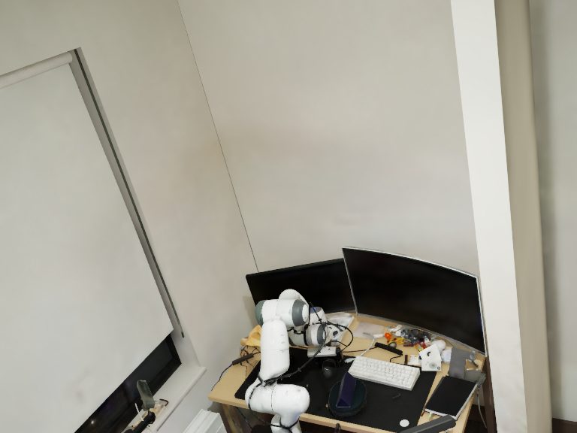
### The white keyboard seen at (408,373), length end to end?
~0.32 m

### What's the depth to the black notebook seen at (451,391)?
~2.50 m

